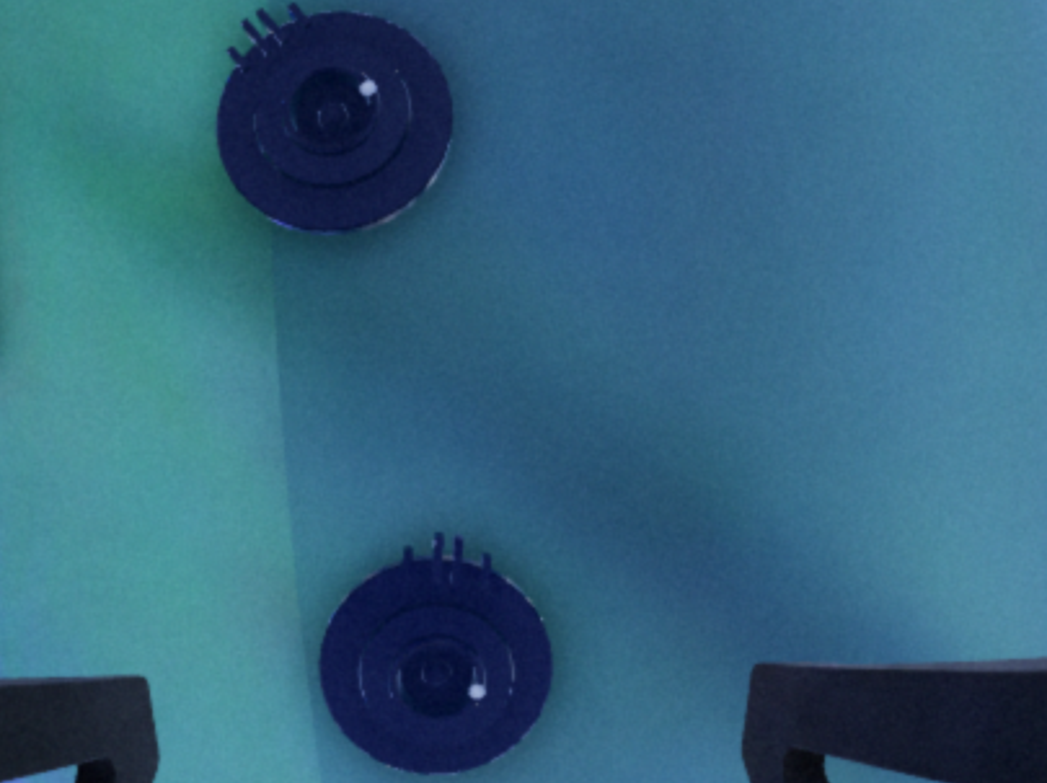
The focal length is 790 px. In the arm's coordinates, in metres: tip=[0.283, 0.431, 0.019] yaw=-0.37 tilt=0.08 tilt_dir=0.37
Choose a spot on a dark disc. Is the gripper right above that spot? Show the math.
Dark disc: pixel (358, 122)
Where the gripper would land: (432, 587)
Gap right in the image ~ -0.017 m
Gap up in the image ~ 0.105 m
Image right, in the arm's axes = (cos(yaw), sin(yaw)) = (cos(-0.37), sin(-0.37)) = (0.932, -0.362)
Image up, in the arm's axes = (-sin(yaw), cos(yaw)) = (0.362, 0.932)
Move = gap right * image right + gap up * image up = -0.017 * (0.932, -0.362) + 0.105 * (0.362, 0.932) = (0.022, 0.104) m
New position = tip + move = (0.283, 0.431) + (0.022, 0.104) = (0.305, 0.535) m
Length of the move = sqrt(0.022**2 + 0.104**2) = 0.106 m
Lined up (within 0.02 m)? 0.106 >= 0.02, so no
